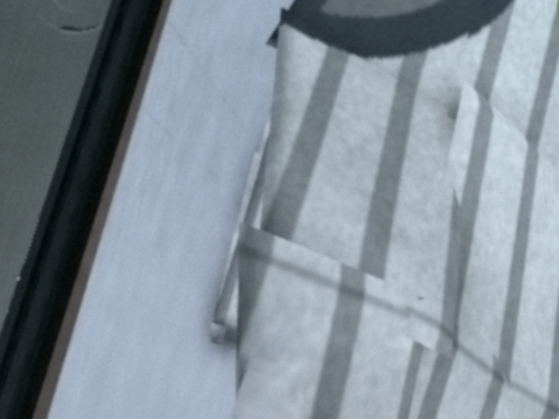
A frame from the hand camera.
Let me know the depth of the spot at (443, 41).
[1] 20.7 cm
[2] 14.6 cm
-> [1]
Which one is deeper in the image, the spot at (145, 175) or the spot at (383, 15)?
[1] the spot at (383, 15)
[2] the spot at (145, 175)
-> [2]
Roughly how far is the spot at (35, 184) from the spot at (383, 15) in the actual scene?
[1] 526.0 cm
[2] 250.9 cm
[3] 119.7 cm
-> [3]
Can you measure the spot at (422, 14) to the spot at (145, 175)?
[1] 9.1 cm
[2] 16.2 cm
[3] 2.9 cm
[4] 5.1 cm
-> [2]
